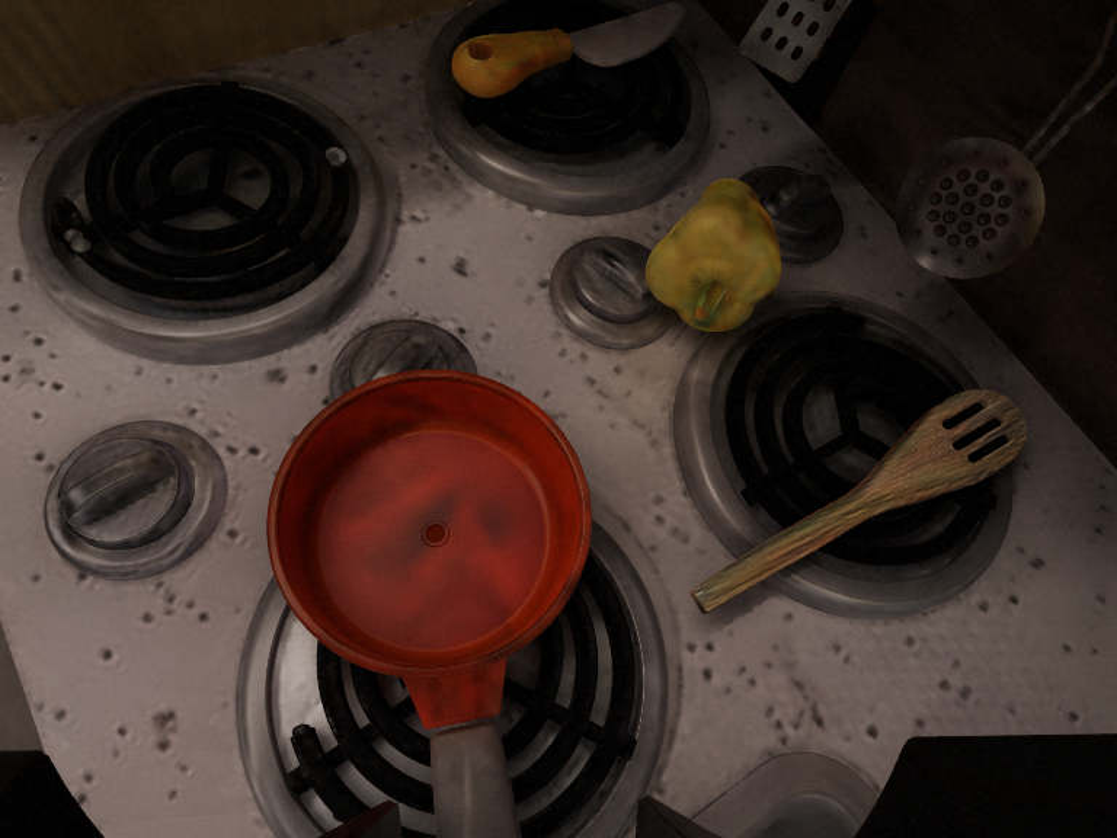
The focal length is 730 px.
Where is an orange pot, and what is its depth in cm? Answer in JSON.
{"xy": [455, 531], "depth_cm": 22.9}
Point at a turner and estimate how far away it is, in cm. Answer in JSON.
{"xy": [786, 69], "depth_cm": 28.2}
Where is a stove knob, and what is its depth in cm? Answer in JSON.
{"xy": [108, 488], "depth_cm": 22.0}
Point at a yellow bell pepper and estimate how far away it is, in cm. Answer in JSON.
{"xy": [732, 253], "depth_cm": 26.0}
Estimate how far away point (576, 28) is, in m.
0.339
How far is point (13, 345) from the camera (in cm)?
25.6
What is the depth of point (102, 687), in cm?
21.6
